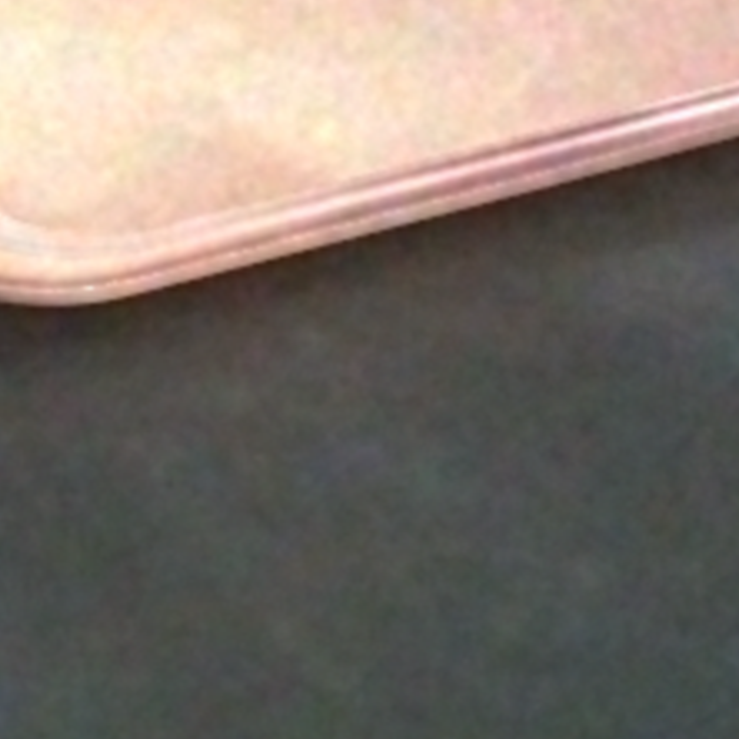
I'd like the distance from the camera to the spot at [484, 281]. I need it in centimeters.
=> I'd say 33.3 cm.
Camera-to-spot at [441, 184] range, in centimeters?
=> 32.5 cm.
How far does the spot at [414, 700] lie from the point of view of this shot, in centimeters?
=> Estimated at 27.2 cm.
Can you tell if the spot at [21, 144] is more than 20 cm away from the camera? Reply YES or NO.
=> YES
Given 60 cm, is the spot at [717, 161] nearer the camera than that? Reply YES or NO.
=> YES
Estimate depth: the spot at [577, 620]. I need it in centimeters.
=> It's roughly 28.4 cm from the lens.
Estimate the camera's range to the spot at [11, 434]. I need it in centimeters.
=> I'd estimate 30.3 cm.
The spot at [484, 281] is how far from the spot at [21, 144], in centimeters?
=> Roughly 5.7 cm in a straight line.
